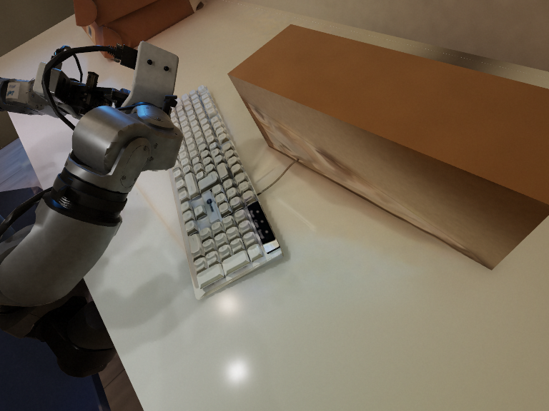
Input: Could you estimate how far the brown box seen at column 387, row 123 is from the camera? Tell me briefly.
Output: 26.4 centimeters from the camera.
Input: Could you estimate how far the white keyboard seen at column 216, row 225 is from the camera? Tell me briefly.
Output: 40.9 centimeters from the camera.
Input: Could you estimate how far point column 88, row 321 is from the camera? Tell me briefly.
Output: 48.2 centimeters from the camera.
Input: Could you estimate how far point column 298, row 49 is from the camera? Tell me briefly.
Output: 36.8 centimeters from the camera.
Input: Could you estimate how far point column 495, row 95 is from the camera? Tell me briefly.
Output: 25.2 centimeters from the camera.
